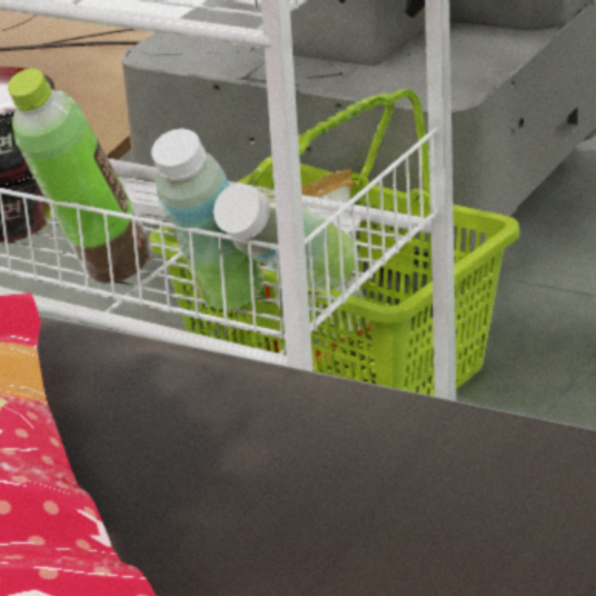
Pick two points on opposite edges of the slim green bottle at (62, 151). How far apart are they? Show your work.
Actual span ≈ 5.9 cm
Edges: (30, 169), (95, 134)
Span in the image = √((95 - 30)² + (169 - 134)²) = 74 px
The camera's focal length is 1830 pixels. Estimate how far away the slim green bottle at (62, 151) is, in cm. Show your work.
Depth = focal length × actual span / span in the image = 1830 × 5.9 / 74 = 145.9 cm
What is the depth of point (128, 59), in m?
2.36
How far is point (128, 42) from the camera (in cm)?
305.8
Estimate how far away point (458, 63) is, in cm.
224.2
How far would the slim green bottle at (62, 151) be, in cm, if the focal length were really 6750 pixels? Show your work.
Depth = focal length × actual span / span in the image = 6750 × 5.9 / 74 = 538.2 cm
